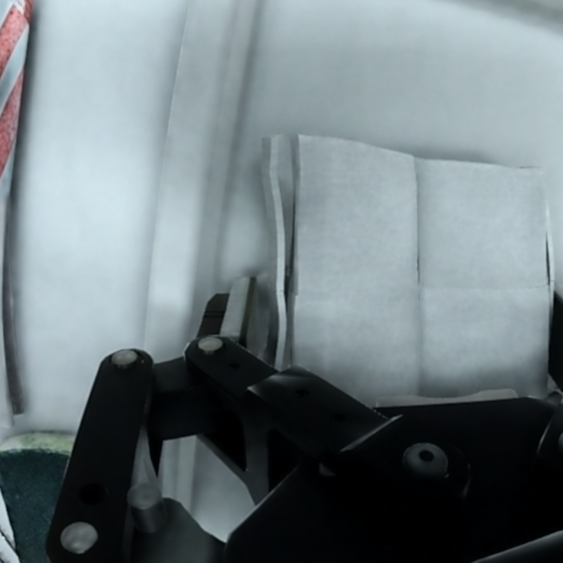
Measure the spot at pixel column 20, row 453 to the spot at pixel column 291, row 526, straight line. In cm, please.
14 centimeters
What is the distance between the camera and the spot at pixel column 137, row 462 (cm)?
9 centimeters
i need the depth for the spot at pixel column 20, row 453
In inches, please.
7 inches
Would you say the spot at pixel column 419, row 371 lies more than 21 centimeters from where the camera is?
no
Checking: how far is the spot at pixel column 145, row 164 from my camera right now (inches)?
6 inches
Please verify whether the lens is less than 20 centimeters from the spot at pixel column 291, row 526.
yes
